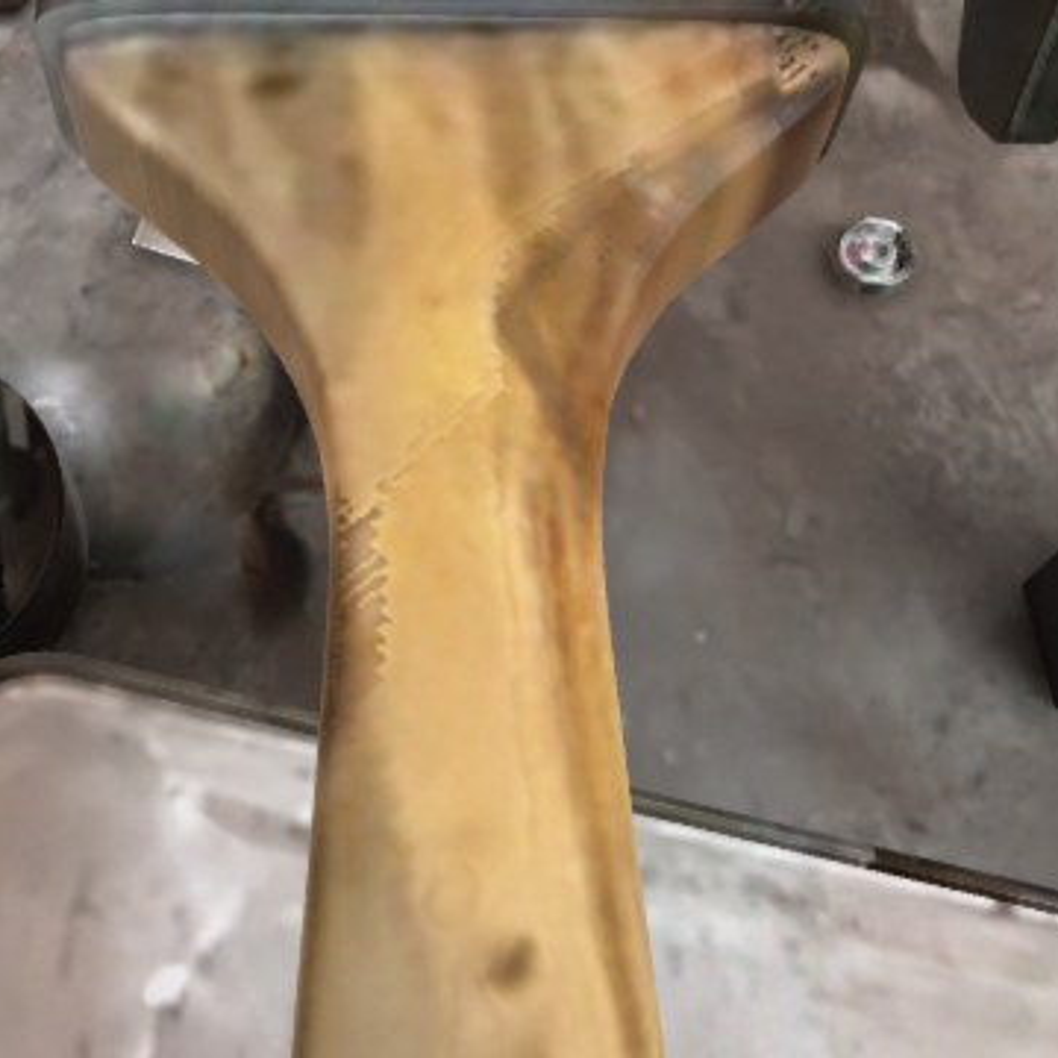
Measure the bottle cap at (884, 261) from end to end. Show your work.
Real span ≈ 2.8 cm
Opposite edges: (838, 238), (910, 274)
Span in pixels = √((910 − 838)² + (274 − 238)²) = 80 px
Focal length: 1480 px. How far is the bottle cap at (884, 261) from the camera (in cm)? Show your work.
Distance from the camera = focal length × real span / span in pixels = 1480 × 2.8 / 80 = 51.8 cm
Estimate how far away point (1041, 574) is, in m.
0.468
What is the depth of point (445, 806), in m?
0.088
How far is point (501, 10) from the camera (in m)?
0.112
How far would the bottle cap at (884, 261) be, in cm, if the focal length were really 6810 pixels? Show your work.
Distance from the camera = focal length × real span / span in pixels = 6810 × 2.8 / 80 = 238.3 cm
